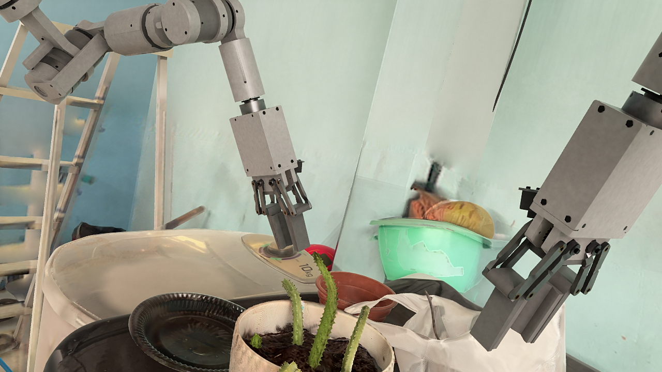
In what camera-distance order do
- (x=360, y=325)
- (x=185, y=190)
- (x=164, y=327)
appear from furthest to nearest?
(x=185, y=190), (x=164, y=327), (x=360, y=325)

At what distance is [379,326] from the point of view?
0.73 m

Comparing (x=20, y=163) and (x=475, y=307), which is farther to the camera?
(x=20, y=163)

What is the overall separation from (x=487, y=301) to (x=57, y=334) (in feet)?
2.73

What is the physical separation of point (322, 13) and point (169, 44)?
1033mm

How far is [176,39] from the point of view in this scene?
0.77m

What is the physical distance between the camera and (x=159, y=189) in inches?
78.44

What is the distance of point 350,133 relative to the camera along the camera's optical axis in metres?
1.64

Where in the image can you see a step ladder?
[12, 310]

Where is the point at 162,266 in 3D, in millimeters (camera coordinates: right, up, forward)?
(-334, -160, 1146)

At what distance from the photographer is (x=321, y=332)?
539mm

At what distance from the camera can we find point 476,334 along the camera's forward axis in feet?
1.59

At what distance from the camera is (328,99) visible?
1.75 metres

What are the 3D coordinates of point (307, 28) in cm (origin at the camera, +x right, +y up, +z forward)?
(-7.5, 51.1, 187.3)

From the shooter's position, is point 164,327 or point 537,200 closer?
point 537,200

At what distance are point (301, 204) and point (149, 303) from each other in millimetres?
250

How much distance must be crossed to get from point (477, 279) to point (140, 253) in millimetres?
691

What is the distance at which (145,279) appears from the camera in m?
1.08
